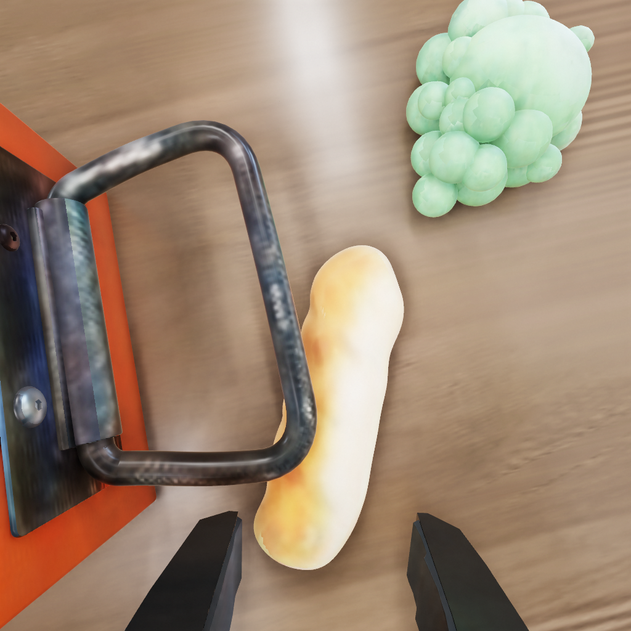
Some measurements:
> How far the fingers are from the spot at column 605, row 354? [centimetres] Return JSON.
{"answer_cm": 11.7}
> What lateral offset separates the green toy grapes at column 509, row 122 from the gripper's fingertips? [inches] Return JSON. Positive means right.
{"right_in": 2.2}
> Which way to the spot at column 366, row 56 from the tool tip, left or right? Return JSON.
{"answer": "right"}
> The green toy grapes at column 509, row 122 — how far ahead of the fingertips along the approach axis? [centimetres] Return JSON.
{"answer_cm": 4.3}
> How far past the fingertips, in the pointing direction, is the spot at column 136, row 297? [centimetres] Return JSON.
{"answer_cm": 5.1}
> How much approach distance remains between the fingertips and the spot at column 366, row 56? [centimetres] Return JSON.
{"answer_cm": 9.5}
